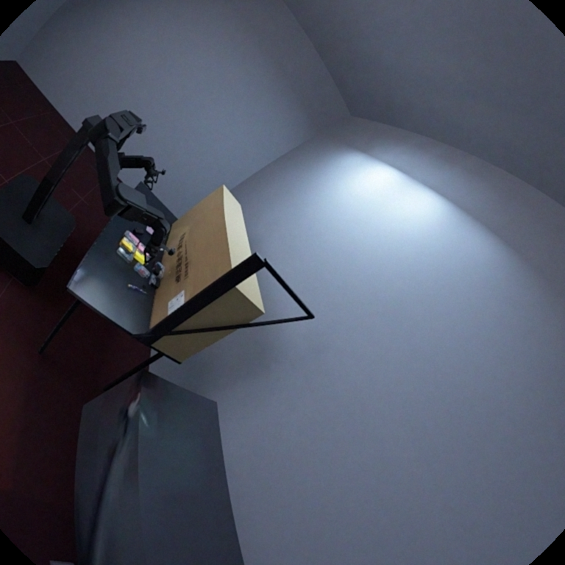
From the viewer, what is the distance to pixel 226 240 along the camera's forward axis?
3.599ft

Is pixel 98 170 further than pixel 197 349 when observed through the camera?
No

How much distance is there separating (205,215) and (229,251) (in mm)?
542

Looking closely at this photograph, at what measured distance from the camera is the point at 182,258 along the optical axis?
1.24 metres

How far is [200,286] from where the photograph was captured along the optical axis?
99.4 cm

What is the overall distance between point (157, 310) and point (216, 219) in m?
0.55

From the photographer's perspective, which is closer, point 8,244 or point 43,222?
point 8,244

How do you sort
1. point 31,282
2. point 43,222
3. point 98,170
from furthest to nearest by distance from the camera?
1. point 43,222
2. point 31,282
3. point 98,170

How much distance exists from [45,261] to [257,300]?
1.29 metres

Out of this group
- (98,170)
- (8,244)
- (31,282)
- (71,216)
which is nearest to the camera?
(98,170)

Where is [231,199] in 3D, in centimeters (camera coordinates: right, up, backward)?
(-33.6, 54.4, -161.7)

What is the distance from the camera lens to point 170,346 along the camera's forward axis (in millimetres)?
1010

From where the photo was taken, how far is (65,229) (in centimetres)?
128.8

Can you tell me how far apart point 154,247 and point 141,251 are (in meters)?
0.23

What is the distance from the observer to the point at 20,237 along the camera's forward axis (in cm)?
91.2

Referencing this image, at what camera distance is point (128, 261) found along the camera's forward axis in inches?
43.05

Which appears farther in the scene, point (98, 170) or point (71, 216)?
point (71, 216)

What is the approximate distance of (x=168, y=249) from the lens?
1129 mm

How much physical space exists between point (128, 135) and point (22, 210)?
0.83m

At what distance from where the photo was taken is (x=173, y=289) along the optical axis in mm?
1110

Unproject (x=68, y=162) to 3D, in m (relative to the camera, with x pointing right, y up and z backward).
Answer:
(-1.099, 0.615, -0.905)

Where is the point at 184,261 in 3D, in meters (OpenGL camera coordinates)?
(-0.485, 0.104, -1.212)

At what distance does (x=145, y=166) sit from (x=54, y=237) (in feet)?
2.48
